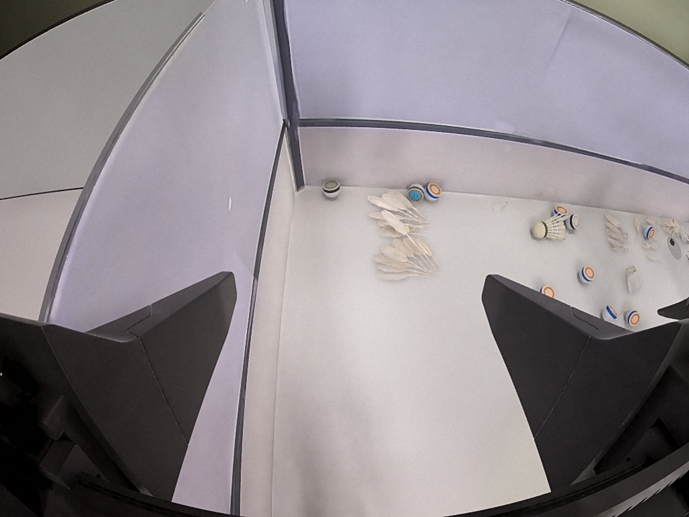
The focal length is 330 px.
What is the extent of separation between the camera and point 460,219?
1.624 feet

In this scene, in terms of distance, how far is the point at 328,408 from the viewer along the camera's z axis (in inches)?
14.73

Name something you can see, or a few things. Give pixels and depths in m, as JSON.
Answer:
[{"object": "cream shuttlecock", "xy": [540, 230], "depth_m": 0.462}]

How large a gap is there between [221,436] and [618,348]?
247 millimetres

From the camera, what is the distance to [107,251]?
102 mm

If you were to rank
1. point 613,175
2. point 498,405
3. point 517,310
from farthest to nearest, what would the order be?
point 613,175, point 498,405, point 517,310

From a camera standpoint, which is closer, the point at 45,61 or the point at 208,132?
the point at 208,132

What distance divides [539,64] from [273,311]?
16.97 inches

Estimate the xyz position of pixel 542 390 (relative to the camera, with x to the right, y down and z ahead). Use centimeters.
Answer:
(5.3, 3.6, 7.2)

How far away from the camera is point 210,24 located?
0.16 metres

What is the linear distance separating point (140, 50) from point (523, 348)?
46.0 cm

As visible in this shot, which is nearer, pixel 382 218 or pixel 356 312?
pixel 356 312

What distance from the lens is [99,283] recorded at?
97 mm

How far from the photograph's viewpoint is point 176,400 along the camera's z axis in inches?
2.68

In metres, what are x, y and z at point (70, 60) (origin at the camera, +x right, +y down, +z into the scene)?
(-0.370, -0.268, 0.272)

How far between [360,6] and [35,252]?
2.379 feet

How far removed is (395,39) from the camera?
0.934 ft

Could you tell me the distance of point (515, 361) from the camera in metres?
0.09
